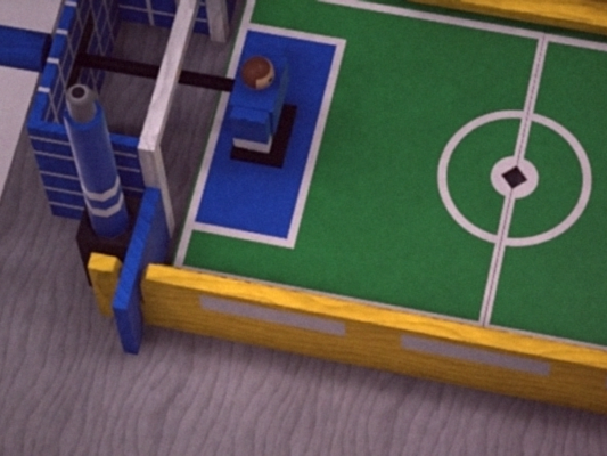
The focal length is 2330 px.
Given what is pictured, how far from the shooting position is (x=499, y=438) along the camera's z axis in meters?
0.821

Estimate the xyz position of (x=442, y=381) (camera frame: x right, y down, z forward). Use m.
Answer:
(0.050, 0.055, 0.830)

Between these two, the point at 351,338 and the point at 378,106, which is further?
the point at 378,106

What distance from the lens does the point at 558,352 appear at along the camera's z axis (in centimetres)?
79.1

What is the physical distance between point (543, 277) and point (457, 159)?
57 millimetres

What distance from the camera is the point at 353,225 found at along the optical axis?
849mm

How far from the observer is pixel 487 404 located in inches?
32.55

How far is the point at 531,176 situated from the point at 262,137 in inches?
3.99

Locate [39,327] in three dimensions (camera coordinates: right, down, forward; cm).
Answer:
(-9.6, 3.6, 84.7)

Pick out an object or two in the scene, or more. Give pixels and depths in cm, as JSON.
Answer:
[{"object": "striped blue cylinder", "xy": [91, 115], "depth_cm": 74.9}, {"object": "side board", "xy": [427, 334], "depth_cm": 79.7}, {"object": "blue keeper", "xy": [249, 110], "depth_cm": 82.8}]

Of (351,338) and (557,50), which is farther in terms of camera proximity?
(557,50)

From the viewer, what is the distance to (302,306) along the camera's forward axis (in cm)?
80.3

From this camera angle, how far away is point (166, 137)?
2.888 feet

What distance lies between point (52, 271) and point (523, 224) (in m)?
0.173

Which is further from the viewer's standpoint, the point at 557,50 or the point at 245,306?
the point at 557,50

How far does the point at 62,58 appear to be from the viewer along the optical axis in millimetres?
822

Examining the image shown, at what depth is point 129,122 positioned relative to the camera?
2.899 ft

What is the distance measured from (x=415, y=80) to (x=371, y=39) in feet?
0.080
